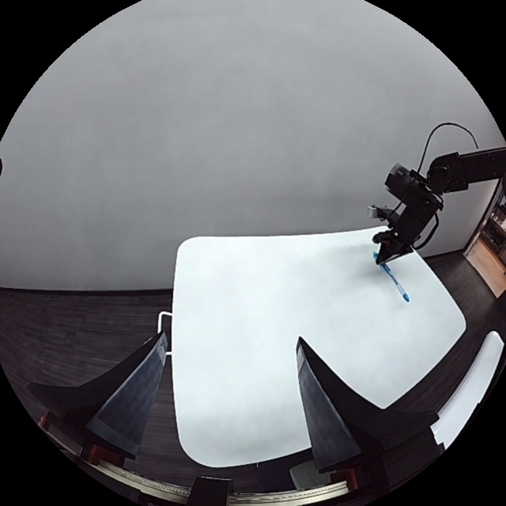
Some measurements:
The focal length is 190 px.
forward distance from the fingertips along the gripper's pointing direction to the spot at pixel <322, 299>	204 mm.
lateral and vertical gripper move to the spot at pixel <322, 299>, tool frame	149 mm to the right, then 124 mm down.
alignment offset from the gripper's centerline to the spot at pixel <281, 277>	76 mm to the right, then 101 mm down.
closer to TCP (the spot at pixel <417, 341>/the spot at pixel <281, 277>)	The spot at pixel <281, 277>.
